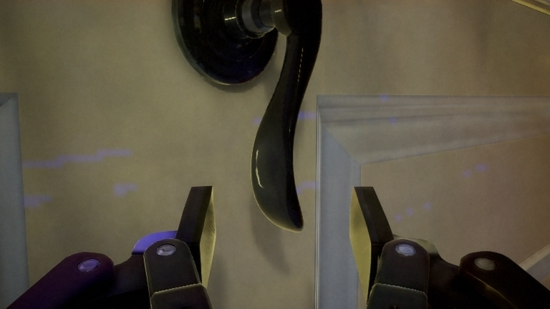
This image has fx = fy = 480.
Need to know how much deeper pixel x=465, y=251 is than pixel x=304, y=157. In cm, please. Estimated 18.4 centimeters.
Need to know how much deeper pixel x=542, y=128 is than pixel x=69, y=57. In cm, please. Estimated 43.7 centimeters.
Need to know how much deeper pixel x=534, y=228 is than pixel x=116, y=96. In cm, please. Estimated 42.2 centimeters.
